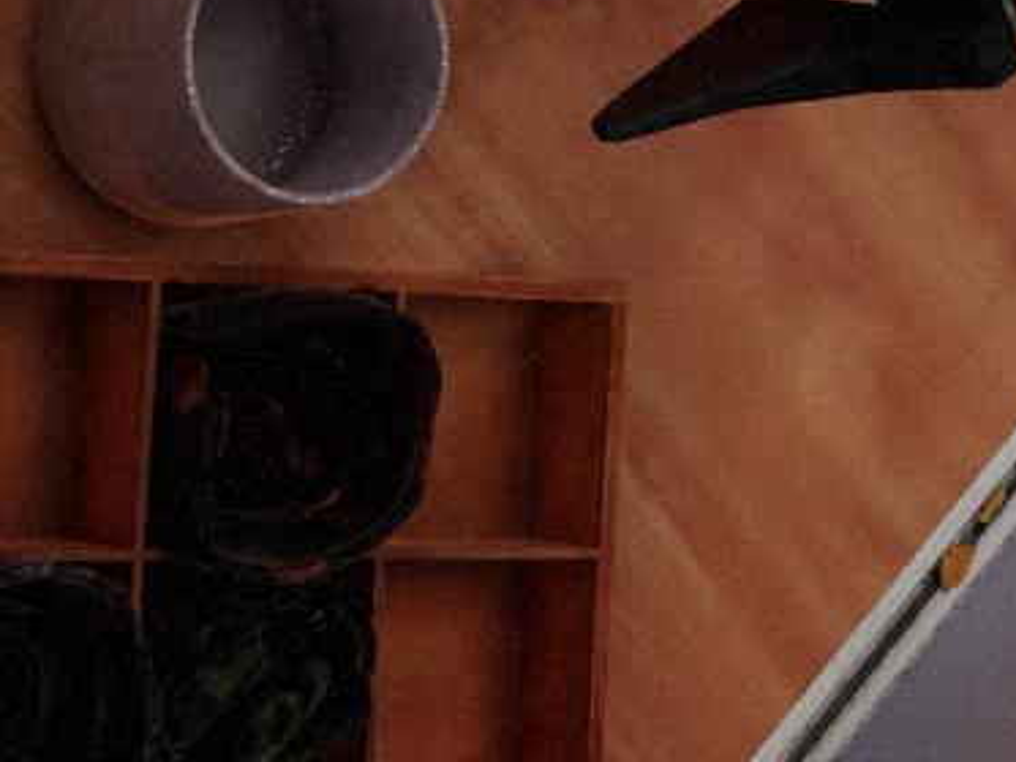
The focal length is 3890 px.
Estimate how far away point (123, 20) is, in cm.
114.2
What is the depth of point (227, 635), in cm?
115.4
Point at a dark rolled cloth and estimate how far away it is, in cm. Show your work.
Position in the image: (363, 390)
Endpoints: (284, 584), (304, 289)
Span in the image = sqrt((304 - 284)^2 + (584 - 289)^2) = 296 px
Real span ≈ 8.8 cm
Depth = focal length * real span / span in the image = 3890 * 8.8 / 296 = 115.6 cm
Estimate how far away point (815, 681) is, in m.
1.380
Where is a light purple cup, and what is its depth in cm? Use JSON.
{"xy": [243, 112], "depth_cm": 121.7}
